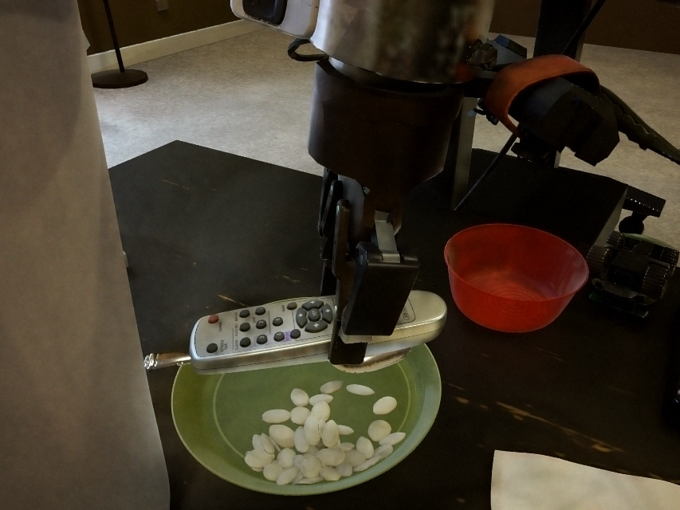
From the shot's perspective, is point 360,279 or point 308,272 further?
point 308,272

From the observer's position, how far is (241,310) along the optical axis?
0.376 m

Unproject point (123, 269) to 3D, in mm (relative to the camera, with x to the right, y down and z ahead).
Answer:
(-89, 6, 234)

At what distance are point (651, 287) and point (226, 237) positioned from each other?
407 mm

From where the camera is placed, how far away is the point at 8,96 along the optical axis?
0.136m

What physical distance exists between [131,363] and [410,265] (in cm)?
13.2

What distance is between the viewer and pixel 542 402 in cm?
40.0

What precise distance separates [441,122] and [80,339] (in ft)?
0.600

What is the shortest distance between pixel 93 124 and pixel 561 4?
1225mm

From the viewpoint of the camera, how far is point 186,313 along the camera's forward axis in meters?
0.488

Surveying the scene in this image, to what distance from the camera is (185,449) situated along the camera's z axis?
37.0 centimetres

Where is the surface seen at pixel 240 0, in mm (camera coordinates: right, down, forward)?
(-50, -129, 285)

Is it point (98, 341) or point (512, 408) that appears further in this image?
point (512, 408)

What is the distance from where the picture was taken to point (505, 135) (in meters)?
1.970

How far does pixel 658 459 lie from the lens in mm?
357

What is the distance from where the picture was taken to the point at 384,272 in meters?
0.264

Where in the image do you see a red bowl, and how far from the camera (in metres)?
[522, 262], 0.525 metres

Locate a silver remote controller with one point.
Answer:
(310,331)

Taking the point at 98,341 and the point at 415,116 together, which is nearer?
the point at 98,341

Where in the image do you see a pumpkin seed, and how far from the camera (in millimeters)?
(310, 437), 365 millimeters
